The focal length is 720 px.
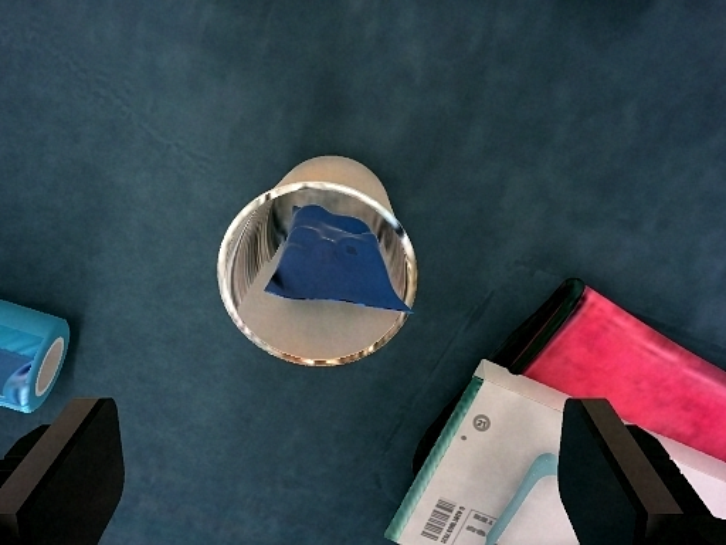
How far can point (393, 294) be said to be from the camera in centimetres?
27.5

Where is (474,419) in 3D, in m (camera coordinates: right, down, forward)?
(0.055, 0.073, 0.358)

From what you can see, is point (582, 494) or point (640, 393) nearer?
point (582, 494)

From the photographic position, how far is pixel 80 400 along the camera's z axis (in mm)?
132

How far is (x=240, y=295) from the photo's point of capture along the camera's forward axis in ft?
0.96

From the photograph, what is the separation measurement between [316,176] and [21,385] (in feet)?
0.58

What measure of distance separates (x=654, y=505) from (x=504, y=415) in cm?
25.8

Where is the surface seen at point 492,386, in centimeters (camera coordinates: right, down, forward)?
(6.3, 5.6, 35.1)

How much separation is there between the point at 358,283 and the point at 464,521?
0.17 metres

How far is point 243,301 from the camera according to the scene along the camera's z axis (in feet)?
0.96

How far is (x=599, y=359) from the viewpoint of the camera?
1.191 ft

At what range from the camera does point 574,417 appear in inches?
5.13

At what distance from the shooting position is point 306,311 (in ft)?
1.06

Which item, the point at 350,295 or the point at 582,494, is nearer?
the point at 582,494

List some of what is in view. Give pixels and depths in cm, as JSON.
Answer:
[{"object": "pale blue curved strip", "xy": [546, 461], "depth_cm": 35.4}, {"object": "white box", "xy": [492, 419], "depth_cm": 35.7}, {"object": "blue snack packet", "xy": [326, 243], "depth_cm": 28.3}]

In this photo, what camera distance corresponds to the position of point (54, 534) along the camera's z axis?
0.11 meters

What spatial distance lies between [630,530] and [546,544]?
11.97 inches

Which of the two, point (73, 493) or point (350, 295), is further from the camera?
point (350, 295)
